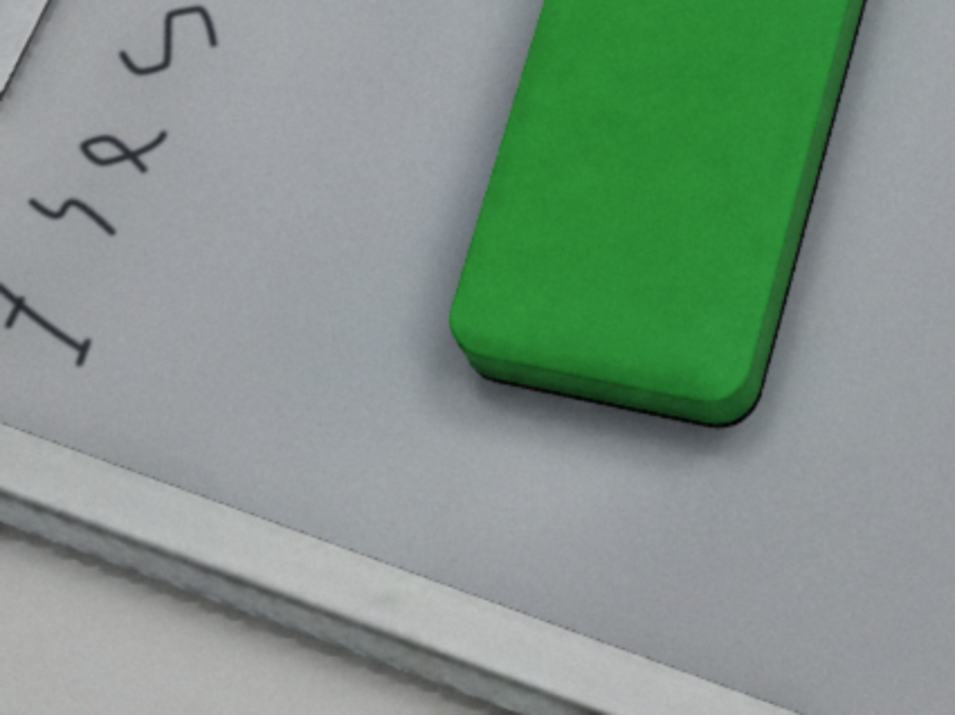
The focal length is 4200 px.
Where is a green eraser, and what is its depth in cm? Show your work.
Position in the image: (614, 225)
Endpoints: (514, 99), (817, 180)
Size in the image = sqrt((817 - 514)^2 + (180 - 99)^2) = 314 px
True size: about 5.8 cm
Distance = focal length * true size / size in the image = 4200 * 5.8 / 314 = 77.6 cm
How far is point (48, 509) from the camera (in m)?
0.77
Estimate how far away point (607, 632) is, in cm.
75.7
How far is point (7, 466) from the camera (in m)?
0.77
